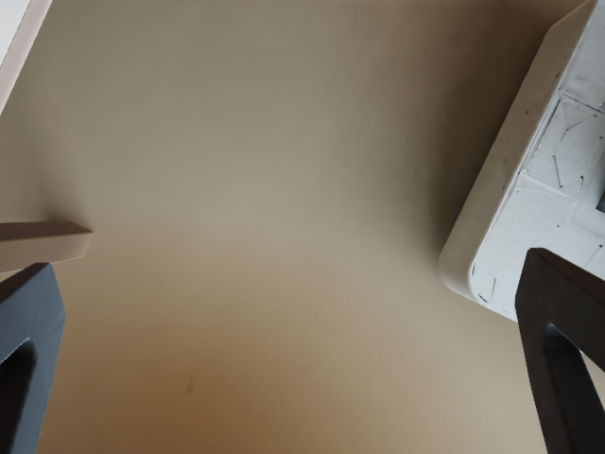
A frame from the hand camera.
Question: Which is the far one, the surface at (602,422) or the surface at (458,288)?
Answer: surface at (458,288)

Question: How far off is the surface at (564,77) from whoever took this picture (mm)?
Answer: 905

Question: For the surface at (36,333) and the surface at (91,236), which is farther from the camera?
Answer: surface at (91,236)

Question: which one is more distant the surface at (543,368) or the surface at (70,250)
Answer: surface at (70,250)

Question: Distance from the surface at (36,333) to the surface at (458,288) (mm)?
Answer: 916

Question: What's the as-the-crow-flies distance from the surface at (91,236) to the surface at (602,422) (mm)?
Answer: 1103

